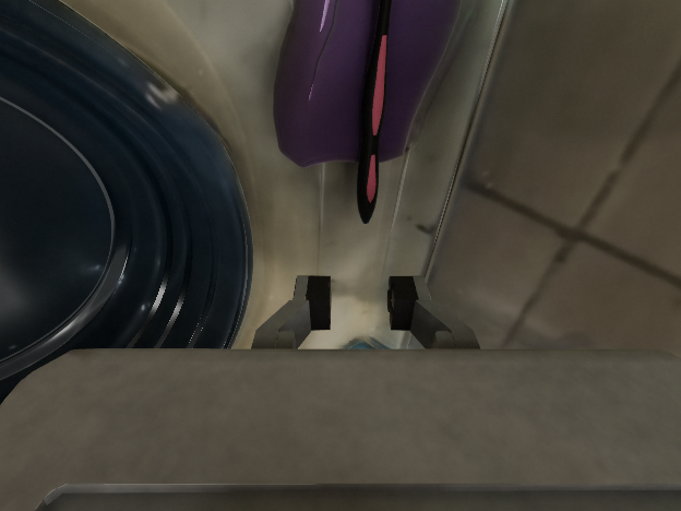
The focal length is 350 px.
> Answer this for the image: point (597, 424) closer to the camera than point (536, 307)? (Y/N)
Y
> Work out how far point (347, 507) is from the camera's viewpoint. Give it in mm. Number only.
76
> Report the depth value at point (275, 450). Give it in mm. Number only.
83
